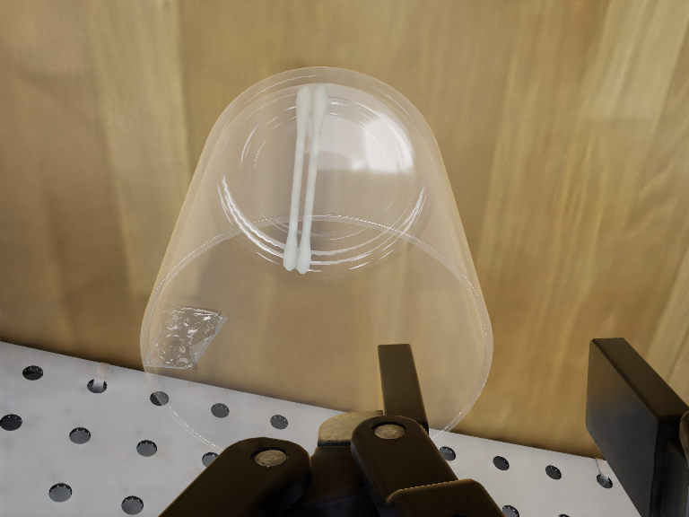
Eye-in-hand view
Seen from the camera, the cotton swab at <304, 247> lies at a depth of 10.8 inches.
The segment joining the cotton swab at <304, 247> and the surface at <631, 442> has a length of 6.1 inches.
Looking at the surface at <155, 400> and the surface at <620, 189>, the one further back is the surface at <155, 400>.
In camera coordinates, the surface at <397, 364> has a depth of 6.0 inches.
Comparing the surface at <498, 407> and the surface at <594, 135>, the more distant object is the surface at <498, 407>.
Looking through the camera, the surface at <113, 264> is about 11.6 inches away.
